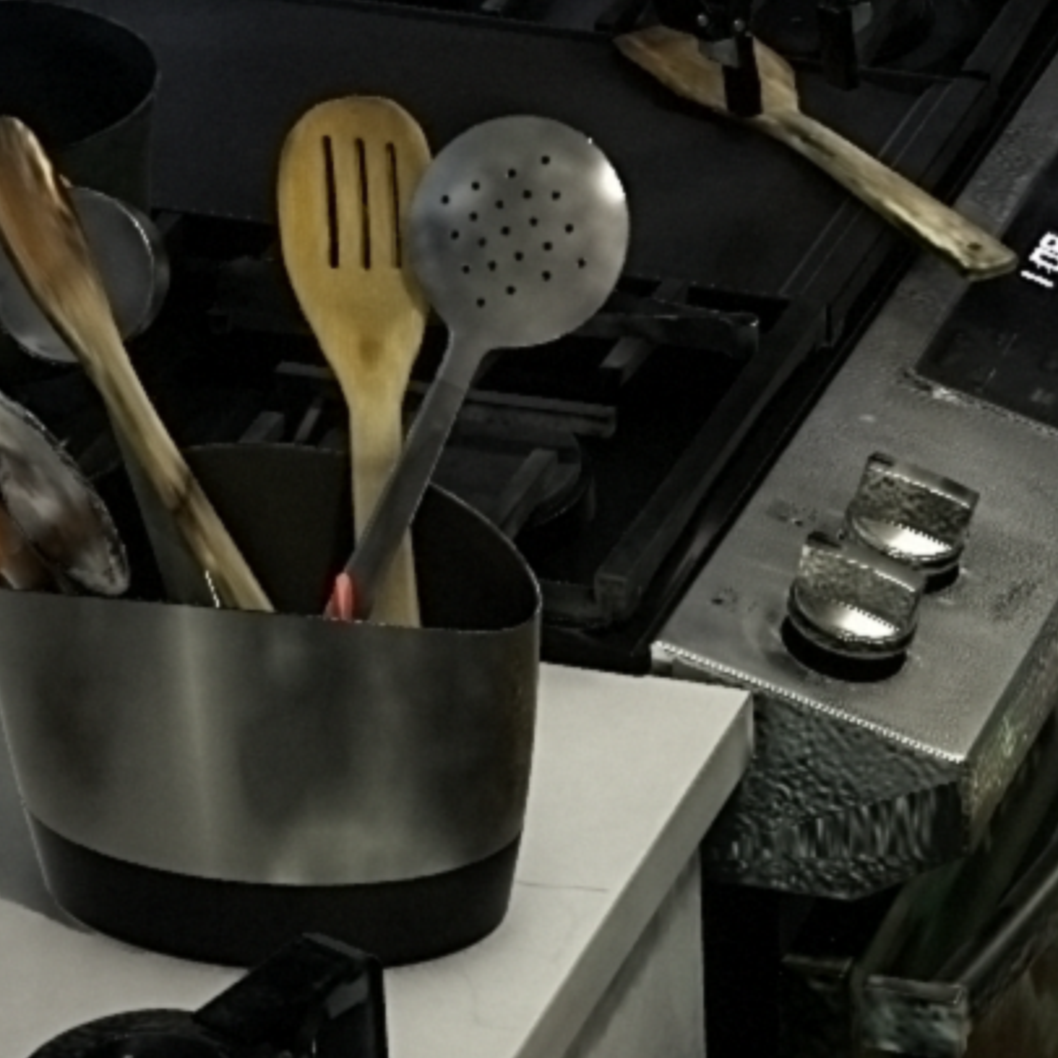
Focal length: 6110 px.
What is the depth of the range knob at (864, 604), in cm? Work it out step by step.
Real size ≈ 5.2 cm
Endpoints: (794, 581), (919, 622)
Apparent size = √((919 - 794)² + (622 - 581)²) = 132 px
Distance from the camera = focal length × real size / apparent size = 6110 × 5.2 / 132 = 240.7 cm
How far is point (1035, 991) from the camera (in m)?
2.727
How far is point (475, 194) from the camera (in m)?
2.206
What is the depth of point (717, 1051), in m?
2.493
